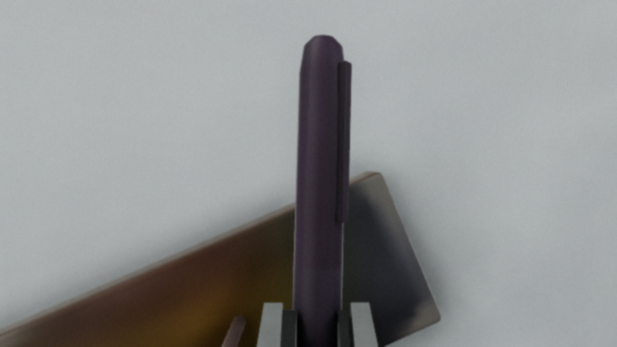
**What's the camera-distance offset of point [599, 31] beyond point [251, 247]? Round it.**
About 3cm.

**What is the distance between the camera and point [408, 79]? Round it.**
About 18cm.

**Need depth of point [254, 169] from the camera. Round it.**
About 18cm.

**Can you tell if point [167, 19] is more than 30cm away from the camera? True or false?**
False.

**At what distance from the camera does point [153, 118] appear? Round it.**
About 18cm.

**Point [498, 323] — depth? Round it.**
About 19cm.

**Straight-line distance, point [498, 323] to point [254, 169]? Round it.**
About 12cm.

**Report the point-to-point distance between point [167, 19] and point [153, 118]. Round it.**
About 4cm.

